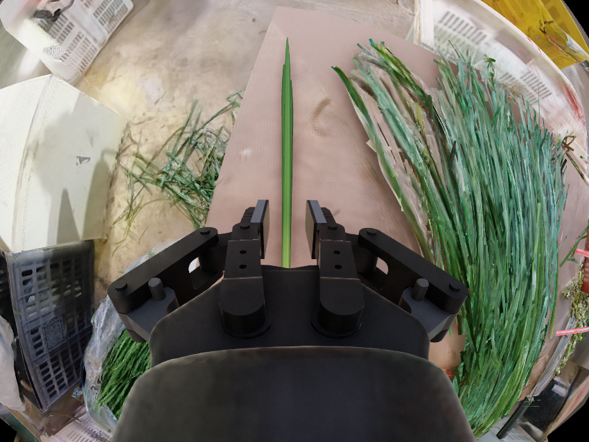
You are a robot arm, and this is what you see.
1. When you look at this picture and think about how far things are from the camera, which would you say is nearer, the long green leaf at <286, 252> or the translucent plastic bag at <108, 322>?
The long green leaf
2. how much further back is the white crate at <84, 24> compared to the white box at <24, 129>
15.4 centimetres
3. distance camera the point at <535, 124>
18.4 centimetres
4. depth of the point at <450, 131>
18.2 centimetres
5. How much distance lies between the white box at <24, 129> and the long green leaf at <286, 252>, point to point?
51.8 centimetres
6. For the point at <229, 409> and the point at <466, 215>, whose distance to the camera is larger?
The point at <466, 215>
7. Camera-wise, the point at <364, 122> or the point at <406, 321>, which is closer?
The point at <406, 321>
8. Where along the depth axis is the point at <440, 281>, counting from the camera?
7.8 centimetres
